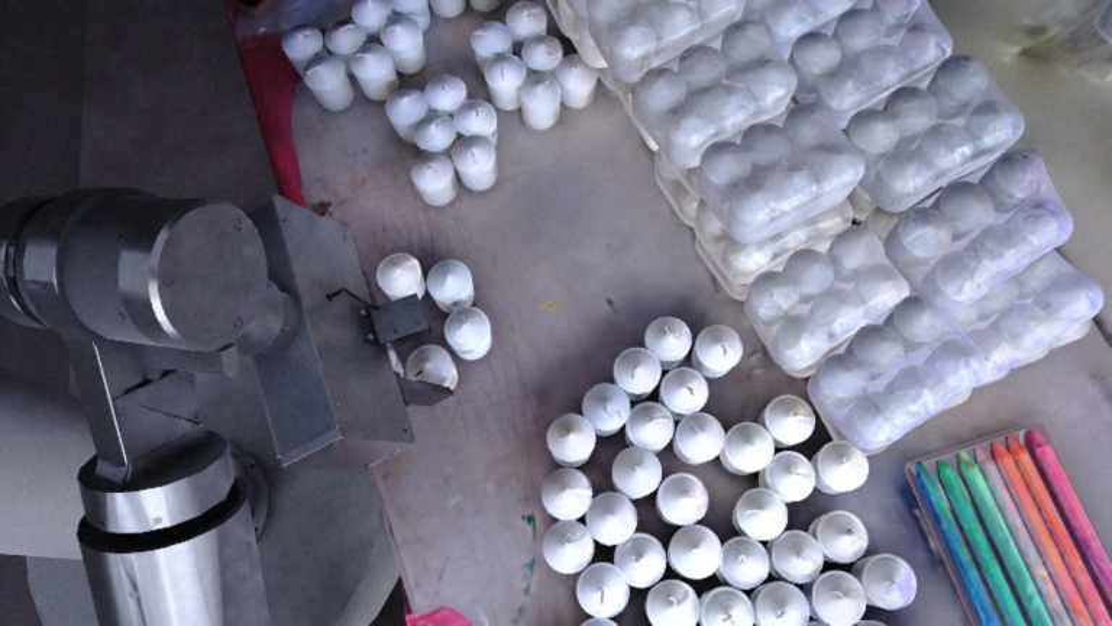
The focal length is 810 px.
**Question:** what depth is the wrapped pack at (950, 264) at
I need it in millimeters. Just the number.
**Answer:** 560

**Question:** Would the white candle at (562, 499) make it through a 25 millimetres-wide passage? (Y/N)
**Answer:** N

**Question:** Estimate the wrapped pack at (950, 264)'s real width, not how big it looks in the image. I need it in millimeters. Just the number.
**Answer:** 77

